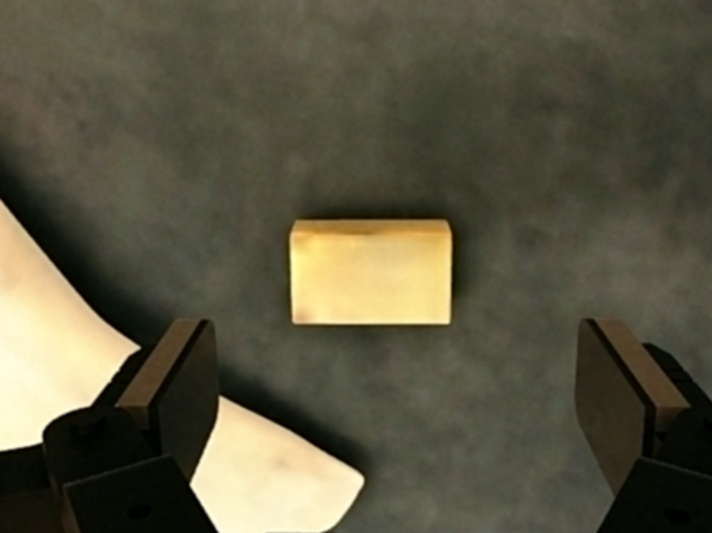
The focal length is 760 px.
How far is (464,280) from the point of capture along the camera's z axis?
0.694 feet

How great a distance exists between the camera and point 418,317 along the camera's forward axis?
0.20 metres

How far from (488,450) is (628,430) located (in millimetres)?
111

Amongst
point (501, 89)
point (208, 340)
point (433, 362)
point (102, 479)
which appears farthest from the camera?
point (433, 362)

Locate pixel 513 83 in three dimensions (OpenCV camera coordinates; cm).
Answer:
(4.1, -4.8, 19.4)

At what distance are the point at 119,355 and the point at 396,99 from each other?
0.10 m

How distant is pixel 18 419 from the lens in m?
0.19

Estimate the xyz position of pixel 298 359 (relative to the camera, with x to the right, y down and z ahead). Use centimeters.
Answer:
(-1.6, 2.6, 22.0)

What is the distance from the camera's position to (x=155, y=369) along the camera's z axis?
0.13 metres

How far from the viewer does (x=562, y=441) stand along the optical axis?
0.23 m

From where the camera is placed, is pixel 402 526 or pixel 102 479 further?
pixel 402 526

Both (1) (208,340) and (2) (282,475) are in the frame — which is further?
(2) (282,475)

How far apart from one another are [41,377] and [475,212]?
0.12 meters

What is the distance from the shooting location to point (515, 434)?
226 millimetres

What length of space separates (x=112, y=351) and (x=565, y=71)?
13.8 centimetres

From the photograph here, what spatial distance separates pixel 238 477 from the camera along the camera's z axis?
209 mm

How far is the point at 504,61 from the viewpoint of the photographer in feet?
0.63

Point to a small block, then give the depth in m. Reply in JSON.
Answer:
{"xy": [369, 267], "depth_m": 0.194}
